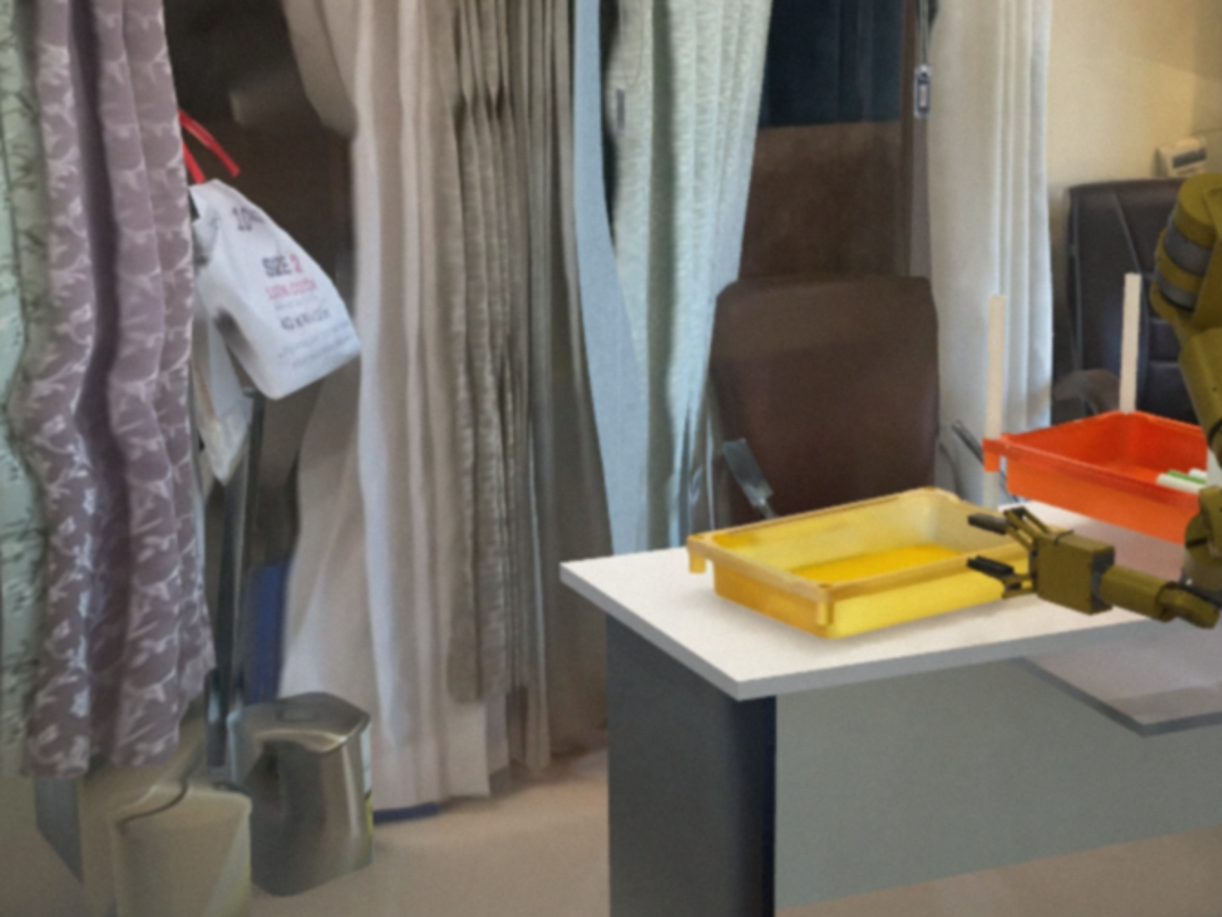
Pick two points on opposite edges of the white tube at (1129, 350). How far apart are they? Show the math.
Physical size ~ 20.8 cm
Endpoints: (1126, 412), (1133, 274)
Size in the image = sqrt((1133 - 1126)**2 + (412 - 274)**2) = 138 px
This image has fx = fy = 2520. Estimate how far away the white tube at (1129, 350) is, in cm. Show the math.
Depth = focal length * physical size / size in the image = 2520 * 20.8 / 138 = 379.8 cm
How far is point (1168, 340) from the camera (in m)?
4.879
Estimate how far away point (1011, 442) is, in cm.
358.5
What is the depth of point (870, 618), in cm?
325.4
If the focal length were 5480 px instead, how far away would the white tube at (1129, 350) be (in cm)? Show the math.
Depth = focal length * physical size / size in the image = 5480 * 20.8 / 138 = 826.0 cm
